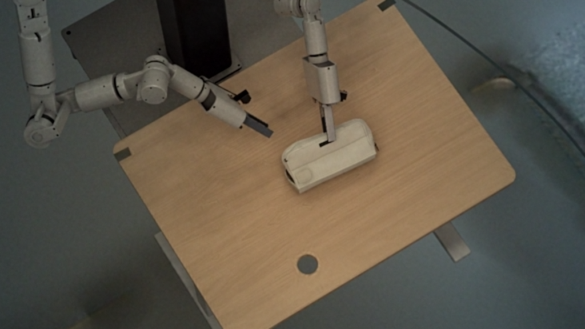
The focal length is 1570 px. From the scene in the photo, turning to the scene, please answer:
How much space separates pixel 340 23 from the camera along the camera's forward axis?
3943 mm

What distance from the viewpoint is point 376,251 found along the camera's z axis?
3.727 meters

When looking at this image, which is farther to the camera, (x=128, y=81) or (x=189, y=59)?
(x=189, y=59)

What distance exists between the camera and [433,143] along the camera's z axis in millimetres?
3824

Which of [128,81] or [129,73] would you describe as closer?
[128,81]

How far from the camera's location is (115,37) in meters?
4.368

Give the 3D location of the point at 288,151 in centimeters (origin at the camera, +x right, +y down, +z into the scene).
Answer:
(-1.0, -3.0, 371.5)

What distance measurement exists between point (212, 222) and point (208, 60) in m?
0.610

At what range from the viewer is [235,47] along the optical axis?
4.353m

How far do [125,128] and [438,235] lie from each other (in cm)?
92.5

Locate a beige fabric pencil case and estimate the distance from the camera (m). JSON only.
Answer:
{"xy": [321, 155], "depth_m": 3.733}

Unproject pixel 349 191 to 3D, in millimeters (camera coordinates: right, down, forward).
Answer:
(137, 65, 3782)

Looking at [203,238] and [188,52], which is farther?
[188,52]

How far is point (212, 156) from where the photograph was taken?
12.527 ft

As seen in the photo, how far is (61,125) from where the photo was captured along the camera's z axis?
3545 millimetres

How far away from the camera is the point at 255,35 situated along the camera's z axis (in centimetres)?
436.6

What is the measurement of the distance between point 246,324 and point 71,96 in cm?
66.6

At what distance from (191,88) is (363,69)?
0.501m
